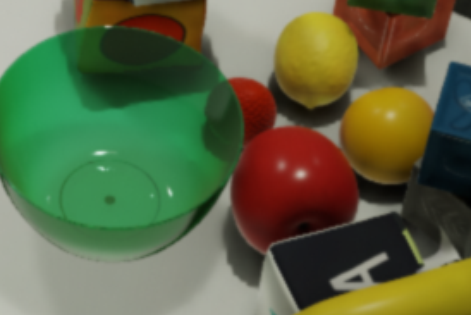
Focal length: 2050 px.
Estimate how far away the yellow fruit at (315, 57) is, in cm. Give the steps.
True size: about 6.0 cm
Edge pixels: (315, 12), (315, 106)
Size in the image = 106 - 12 = 94 px
Depth = focal length * true size / size in the image = 2050 * 6.0 / 94 = 130.9 cm
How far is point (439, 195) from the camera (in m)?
1.222
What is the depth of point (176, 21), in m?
1.288
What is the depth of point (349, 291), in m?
1.136
